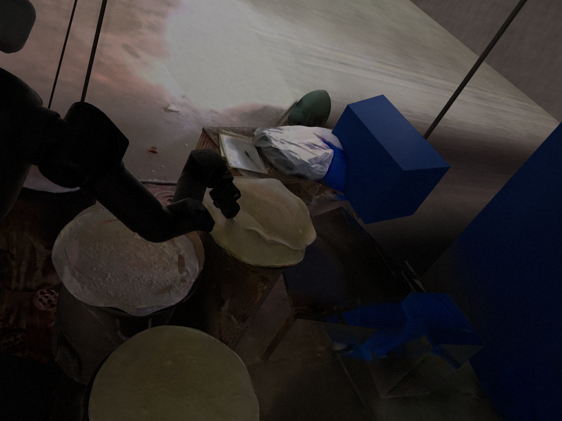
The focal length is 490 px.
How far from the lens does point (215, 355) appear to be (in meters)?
1.278

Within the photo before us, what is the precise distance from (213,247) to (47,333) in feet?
2.307

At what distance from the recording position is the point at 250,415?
3.920ft

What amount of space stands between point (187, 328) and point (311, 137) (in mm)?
1357

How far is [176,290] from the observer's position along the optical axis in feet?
4.513

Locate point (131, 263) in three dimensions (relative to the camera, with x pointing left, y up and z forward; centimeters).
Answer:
(41.8, -14.9, 137.4)

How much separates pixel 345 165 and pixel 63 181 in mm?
1725

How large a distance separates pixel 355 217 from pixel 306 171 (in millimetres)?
826

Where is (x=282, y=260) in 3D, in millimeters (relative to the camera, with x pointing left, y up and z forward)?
(-4, -167, 1655)

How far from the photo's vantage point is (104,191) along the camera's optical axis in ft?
3.009

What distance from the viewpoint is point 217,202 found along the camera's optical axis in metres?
1.494

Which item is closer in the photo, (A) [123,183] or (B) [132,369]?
(A) [123,183]

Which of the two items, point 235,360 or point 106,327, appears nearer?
point 235,360

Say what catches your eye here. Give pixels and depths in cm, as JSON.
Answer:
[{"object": "flat white rectangular panel", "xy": [233, 146], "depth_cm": 232.8}, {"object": "pale yellow disc", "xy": [286, 212], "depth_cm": 180.5}]

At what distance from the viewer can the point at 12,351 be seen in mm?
1809

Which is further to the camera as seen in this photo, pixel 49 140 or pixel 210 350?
pixel 210 350

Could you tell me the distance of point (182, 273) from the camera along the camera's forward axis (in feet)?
4.679

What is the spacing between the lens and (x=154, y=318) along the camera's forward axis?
1.440m
